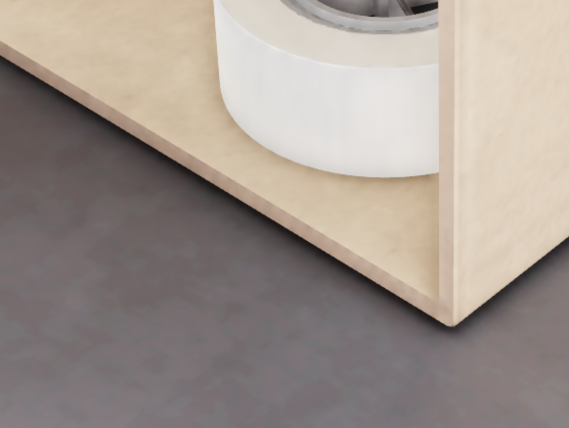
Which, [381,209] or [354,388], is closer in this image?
[354,388]

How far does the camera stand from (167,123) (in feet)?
1.00

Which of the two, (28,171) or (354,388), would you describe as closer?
(354,388)

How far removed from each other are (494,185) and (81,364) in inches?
2.28

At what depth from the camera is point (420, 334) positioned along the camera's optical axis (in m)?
0.28

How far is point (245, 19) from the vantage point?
29.3 cm

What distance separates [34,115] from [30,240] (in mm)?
29

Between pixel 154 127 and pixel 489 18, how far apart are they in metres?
0.07

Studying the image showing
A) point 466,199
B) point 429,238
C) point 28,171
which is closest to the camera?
point 466,199

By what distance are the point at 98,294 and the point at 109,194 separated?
21 millimetres

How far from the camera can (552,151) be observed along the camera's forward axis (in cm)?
27.3

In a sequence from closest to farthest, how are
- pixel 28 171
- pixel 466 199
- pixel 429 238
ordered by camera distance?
pixel 466 199 < pixel 429 238 < pixel 28 171

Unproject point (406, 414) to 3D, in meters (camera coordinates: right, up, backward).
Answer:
(0.015, -0.025, -0.265)

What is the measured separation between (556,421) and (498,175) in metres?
0.03

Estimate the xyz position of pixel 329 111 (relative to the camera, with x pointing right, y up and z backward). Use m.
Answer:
(0.006, 0.014, -0.289)

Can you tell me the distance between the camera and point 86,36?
32.4cm

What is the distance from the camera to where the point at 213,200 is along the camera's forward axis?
299 millimetres

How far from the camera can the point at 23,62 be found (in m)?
0.32

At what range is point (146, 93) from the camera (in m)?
0.31

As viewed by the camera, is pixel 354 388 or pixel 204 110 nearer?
pixel 354 388

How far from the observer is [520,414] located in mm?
264

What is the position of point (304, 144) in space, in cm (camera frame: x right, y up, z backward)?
(0.3, 1.0, -29.5)

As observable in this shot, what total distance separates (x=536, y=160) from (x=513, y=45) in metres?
0.02
